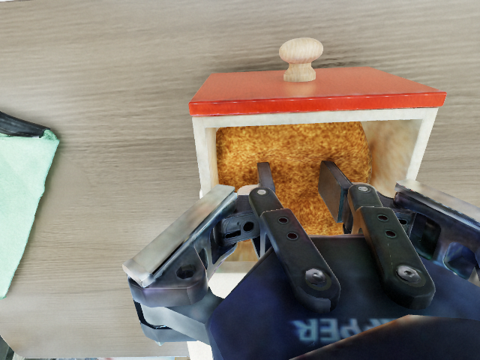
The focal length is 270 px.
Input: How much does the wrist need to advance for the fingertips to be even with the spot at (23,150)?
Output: Estimated 0.060 metres.
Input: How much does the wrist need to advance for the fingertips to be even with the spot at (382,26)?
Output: Estimated 0.062 metres.
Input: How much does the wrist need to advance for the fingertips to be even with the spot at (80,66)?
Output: Estimated 0.068 metres.
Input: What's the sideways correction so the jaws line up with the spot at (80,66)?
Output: Roughly 0.157 metres left.
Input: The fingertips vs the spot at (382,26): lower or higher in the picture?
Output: The fingertips are lower in the picture.
